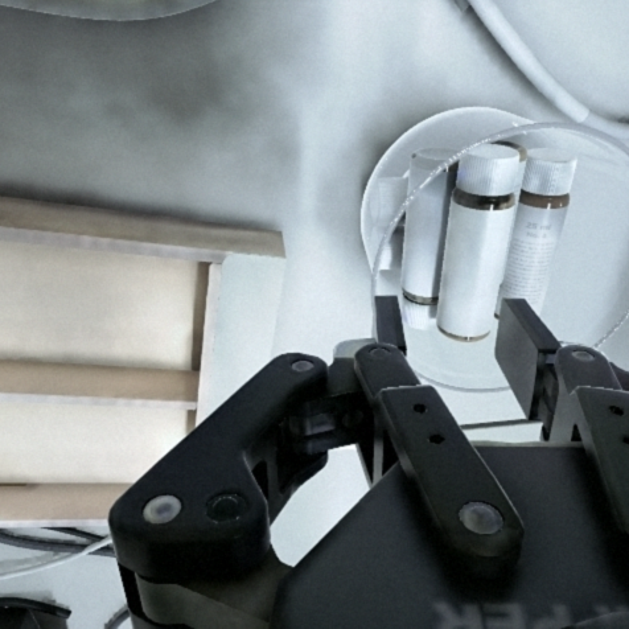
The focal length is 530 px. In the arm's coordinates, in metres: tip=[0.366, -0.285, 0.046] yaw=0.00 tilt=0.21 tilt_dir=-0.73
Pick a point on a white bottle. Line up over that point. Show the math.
White bottle: pixel (473, 323)
Going straight down, the gripper lands at: (388, 224)
Gap right in the image ≈ 0.026 m
Gap up in the image ≈ -0.024 m
Image right, in the arm's axes = (cos(yaw), sin(yaw)) = (cos(0.00), sin(0.00)) = (1.000, 0.000)
Image up, in the arm's axes = (-sin(yaw), cos(yaw)) = (0.000, 1.000)
Move = gap right · image right + gap up · image up = 0.026 · (1.000, 0.000) + (-0.024) · (0.000, 1.000) = (0.026, -0.024) m
Target = tip + move = (0.366, -0.285) + (0.026, -0.024) = (0.392, -0.309) m
Distance to move = √(0.026² + (-0.024)²) = 0.035 m
Lined up already (within 0.02 m)? 0.035 ≥ 0.02, so no
